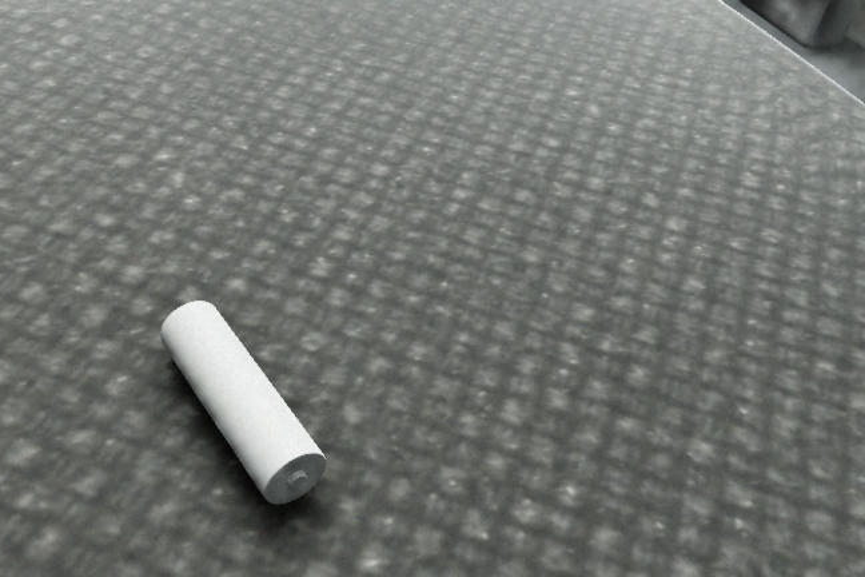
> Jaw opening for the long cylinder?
Around 1.4 centimeters, I'd say.
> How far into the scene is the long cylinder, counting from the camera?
Close to 20.8 centimeters.
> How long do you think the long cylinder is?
close to 5.1 centimeters
